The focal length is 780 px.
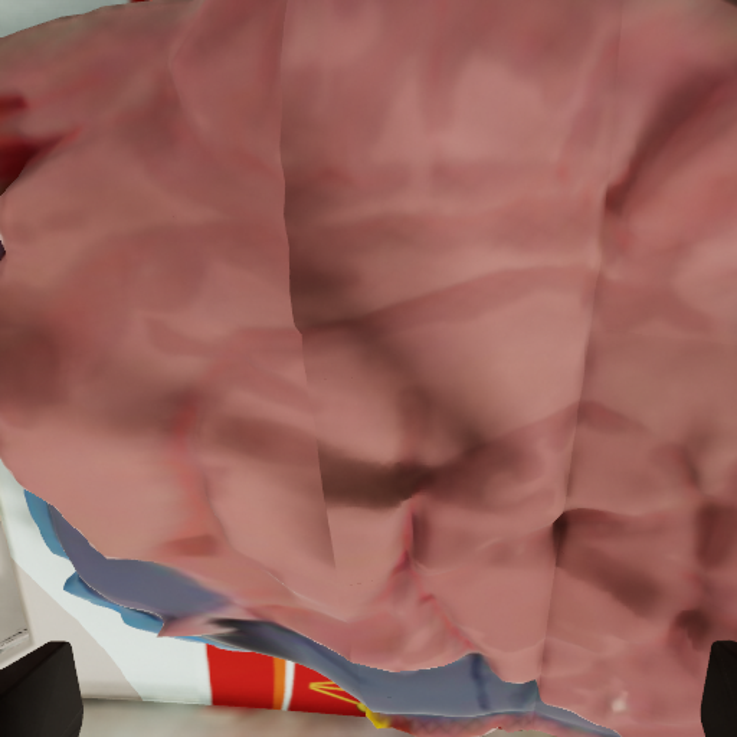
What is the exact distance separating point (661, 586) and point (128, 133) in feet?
0.365

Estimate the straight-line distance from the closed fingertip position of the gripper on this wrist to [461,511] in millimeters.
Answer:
32

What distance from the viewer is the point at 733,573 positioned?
126 mm

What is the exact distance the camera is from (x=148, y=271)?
0.105 meters

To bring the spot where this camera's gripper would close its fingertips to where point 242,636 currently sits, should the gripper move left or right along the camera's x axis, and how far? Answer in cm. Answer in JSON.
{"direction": "left", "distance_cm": 3.1}

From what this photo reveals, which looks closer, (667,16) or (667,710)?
(667,16)

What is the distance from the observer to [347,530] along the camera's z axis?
0.430ft

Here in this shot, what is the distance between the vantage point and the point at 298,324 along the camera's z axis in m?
0.100

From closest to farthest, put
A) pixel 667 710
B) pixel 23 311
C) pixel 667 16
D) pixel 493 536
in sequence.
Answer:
pixel 667 16, pixel 23 311, pixel 493 536, pixel 667 710

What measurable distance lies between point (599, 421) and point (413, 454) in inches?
1.15

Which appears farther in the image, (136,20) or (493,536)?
(493,536)

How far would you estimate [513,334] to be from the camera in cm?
10.6

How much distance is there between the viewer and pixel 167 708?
0.737 ft

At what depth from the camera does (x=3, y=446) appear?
131 millimetres

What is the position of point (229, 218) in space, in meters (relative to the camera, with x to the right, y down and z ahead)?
(-0.017, -0.018, 0.096)

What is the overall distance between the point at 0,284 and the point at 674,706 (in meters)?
0.146

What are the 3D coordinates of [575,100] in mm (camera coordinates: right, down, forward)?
(24, -32, 92)

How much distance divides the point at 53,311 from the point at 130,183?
25 millimetres

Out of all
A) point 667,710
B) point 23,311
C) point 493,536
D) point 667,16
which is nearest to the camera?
point 667,16

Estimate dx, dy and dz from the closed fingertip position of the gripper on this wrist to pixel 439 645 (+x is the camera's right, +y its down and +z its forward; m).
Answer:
(0.012, 0.013, 0.049)

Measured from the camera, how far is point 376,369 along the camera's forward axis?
107mm

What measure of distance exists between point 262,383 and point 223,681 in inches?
5.46

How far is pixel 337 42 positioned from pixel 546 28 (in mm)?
25

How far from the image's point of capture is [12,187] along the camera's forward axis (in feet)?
0.332

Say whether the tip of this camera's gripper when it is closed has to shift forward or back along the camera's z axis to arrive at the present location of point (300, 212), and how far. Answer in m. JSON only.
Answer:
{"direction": "back", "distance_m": 0.020}

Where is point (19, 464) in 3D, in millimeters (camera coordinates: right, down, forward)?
(-59, 16, 132)
